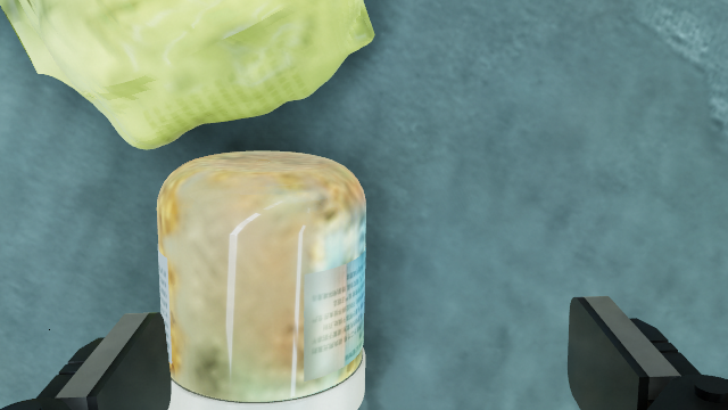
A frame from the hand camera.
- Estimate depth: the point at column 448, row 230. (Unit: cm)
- Roughly 25.9 centimetres
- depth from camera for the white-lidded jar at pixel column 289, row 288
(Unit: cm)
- Roughly 19.7 centimetres
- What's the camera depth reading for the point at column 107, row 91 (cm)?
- Roughly 19.8 centimetres
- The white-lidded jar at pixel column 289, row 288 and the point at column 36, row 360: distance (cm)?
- Roughly 13.6 centimetres
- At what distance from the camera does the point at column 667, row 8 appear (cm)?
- Roughly 24.0 centimetres
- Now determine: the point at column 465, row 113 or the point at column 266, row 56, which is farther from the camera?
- The point at column 465, row 113
